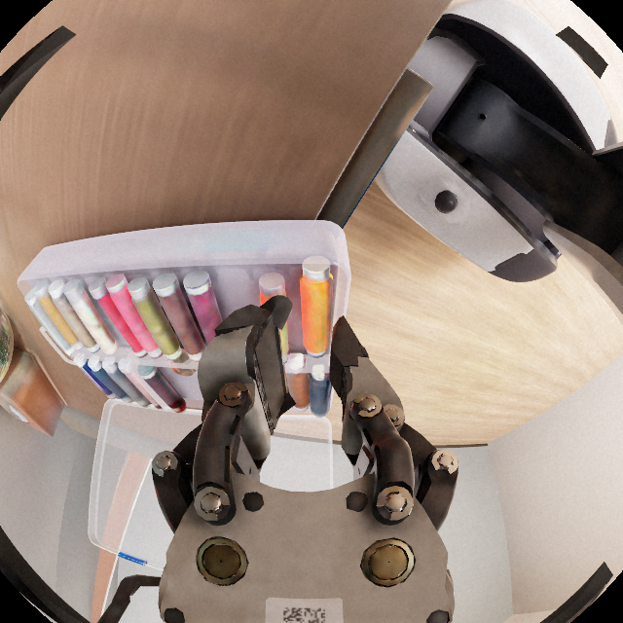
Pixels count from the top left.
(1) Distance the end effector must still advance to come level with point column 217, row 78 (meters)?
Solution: 0.035 m from the fingertips.
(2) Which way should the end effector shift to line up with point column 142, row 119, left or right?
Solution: Left, that's it.
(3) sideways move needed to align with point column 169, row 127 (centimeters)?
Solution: Maybe 6.8 cm left.
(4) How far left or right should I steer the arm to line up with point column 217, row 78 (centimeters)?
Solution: From here, 4.1 cm left.
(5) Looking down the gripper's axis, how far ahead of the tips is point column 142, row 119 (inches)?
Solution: Point column 142, row 119: 1.4 in.
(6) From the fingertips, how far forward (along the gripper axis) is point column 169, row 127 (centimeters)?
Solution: Roughly 3.7 cm ahead of the tips.
